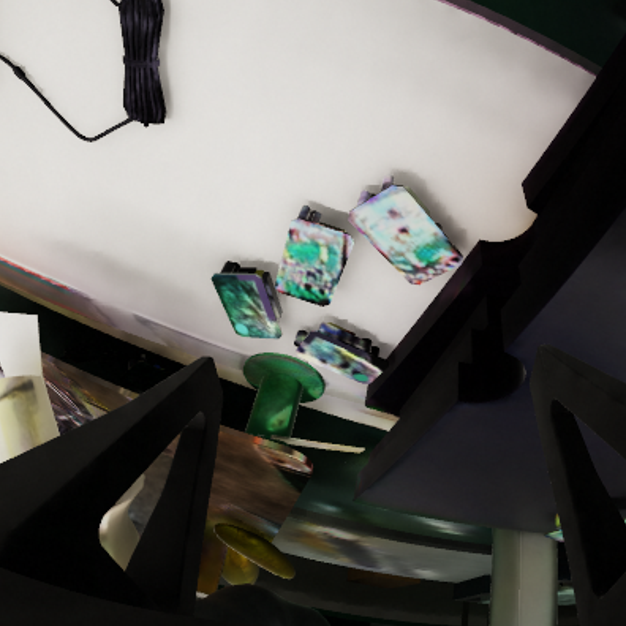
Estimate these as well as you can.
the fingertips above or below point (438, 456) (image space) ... above
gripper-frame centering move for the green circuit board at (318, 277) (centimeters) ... 3.0 to the left, 6.4 down
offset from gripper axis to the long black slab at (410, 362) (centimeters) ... 3.1 to the right, 13.7 down
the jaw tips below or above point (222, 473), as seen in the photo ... above
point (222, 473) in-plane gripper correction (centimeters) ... 13.6 to the left, 28.0 down
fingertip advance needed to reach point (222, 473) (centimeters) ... 17.0
